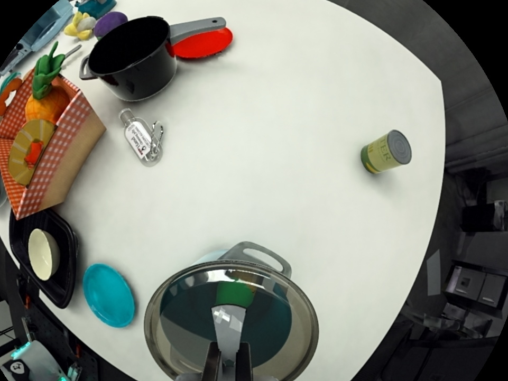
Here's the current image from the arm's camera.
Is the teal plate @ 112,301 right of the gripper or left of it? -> left
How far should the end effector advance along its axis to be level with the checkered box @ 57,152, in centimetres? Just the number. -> 5.6
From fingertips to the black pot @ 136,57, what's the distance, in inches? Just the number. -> 15.8
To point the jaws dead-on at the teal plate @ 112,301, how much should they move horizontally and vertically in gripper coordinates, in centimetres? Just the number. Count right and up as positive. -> (-18.0, -3.8)
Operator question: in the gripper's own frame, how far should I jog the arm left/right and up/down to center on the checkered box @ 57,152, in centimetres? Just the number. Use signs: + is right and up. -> (-21.8, 16.2)
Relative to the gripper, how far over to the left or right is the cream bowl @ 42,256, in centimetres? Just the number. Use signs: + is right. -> -33.9
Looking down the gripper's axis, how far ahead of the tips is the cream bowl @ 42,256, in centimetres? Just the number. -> 11.3
